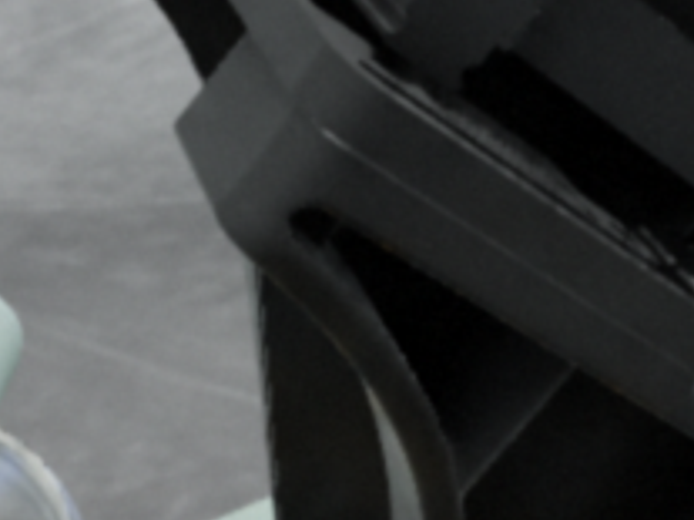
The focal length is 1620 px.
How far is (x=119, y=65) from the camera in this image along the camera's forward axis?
2.751 ft

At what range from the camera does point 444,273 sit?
5.27 inches

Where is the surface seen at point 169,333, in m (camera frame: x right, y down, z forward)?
(-0.068, 0.028, 0.616)

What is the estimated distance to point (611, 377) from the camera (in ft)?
0.475

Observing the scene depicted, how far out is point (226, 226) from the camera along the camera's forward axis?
0.423 feet

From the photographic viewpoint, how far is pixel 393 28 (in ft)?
0.444

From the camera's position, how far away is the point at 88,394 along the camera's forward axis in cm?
59.5

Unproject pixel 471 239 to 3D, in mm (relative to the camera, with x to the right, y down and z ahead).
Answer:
(10, -2, 133)

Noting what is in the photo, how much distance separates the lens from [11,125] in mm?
810

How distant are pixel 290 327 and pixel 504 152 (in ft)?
0.323

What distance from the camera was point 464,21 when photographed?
0.136 meters

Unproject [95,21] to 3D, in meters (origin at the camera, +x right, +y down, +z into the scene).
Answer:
(-0.138, -0.130, 0.896)

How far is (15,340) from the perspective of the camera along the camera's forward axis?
0.429 meters

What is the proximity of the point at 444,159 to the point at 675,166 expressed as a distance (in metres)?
0.037
